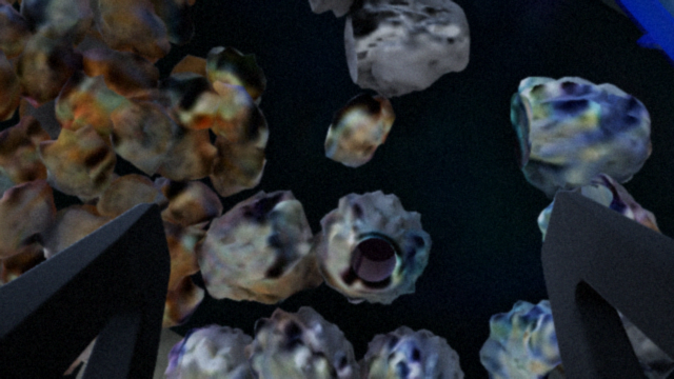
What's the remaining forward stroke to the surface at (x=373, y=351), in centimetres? 6.8
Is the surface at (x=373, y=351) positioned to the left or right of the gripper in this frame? right
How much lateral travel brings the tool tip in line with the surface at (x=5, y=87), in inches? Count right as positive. -4.1
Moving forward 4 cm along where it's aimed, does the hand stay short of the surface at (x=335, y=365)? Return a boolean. true
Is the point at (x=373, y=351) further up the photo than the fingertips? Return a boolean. false
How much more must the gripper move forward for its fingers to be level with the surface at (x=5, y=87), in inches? 3.5
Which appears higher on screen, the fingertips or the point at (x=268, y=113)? the point at (x=268, y=113)
